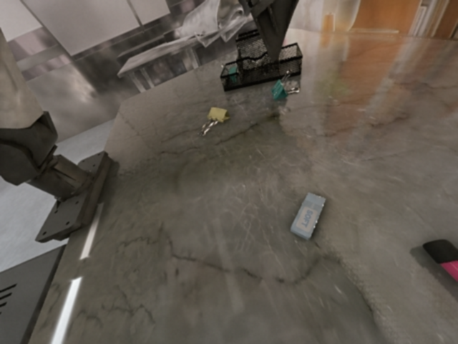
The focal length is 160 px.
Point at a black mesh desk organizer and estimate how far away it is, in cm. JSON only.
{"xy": [296, 72], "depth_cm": 38.4}
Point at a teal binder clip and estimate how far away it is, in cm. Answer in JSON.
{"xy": [279, 90], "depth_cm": 33.7}
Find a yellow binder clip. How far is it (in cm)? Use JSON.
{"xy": [215, 112], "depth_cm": 35.7}
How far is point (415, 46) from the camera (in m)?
0.331
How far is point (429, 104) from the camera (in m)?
0.227
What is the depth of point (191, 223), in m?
0.212
